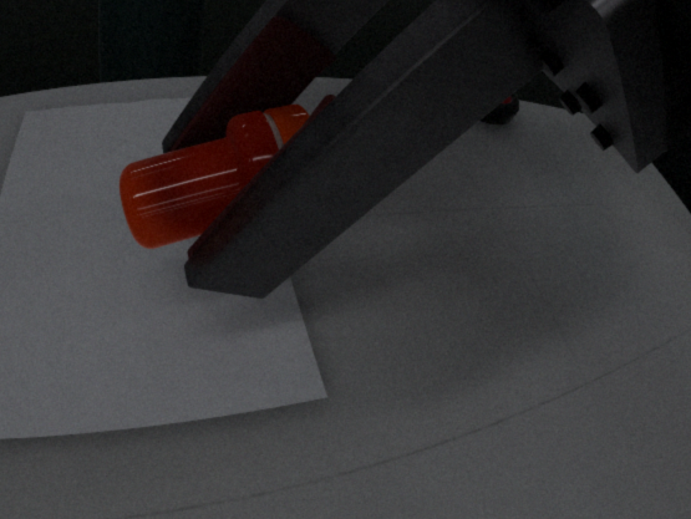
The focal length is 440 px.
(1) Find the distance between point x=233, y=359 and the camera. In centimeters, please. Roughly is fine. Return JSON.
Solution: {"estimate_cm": 12}
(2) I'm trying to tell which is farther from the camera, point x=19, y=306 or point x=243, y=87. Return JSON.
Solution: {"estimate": "point x=19, y=306"}
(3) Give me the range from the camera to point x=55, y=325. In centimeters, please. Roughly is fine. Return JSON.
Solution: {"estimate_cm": 11}
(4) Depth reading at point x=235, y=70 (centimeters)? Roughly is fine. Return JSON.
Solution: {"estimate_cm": 8}
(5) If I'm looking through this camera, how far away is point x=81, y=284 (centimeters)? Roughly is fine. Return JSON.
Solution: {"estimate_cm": 12}
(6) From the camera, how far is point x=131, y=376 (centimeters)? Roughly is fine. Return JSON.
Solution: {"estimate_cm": 11}
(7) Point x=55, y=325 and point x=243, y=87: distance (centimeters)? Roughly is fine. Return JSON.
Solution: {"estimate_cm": 9}
